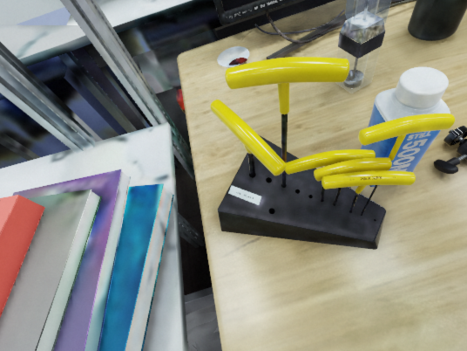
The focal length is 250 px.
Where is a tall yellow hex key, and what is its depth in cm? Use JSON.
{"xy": [297, 65], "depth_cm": 15.2}
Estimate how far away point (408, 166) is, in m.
0.302
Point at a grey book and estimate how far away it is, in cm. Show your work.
Position in the image: (54, 255)
Opposite edges: (9, 293), (66, 311)
Span in pixels = √((66 − 9)² + (311 − 293)²) = 60 px
Physical span ≈ 6.7 cm
Depth = focal length × physical span ÷ span in pixels = 250 × 6.7 ÷ 60 = 27.9 cm
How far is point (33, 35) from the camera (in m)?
0.845
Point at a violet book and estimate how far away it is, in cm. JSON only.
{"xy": [87, 301], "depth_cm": 28.3}
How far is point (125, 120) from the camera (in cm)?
103.4
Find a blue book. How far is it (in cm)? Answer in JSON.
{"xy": [129, 274], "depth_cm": 31.6}
